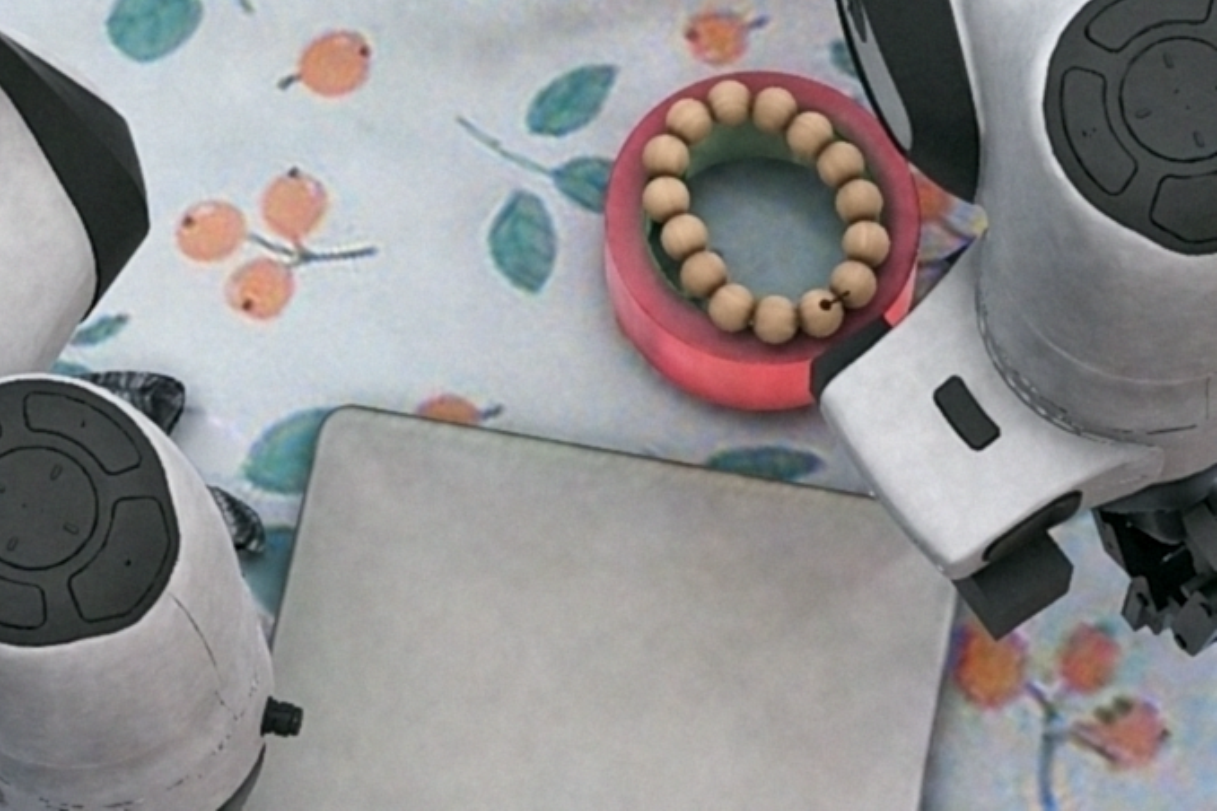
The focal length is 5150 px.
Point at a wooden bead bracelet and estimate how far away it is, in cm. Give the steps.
Position in the image: (726, 307)
Endpoints: (709, 94), (829, 334)
Size in the image = √((829 - 709)² + (334 - 94)²) = 268 px
Actual size ≈ 8.9 cm
Depth = focal length · actual size / size in the image = 5150 · 8.9 / 268 = 171.0 cm
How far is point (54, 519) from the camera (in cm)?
129.1
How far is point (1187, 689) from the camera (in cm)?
163.0
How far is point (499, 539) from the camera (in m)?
1.64
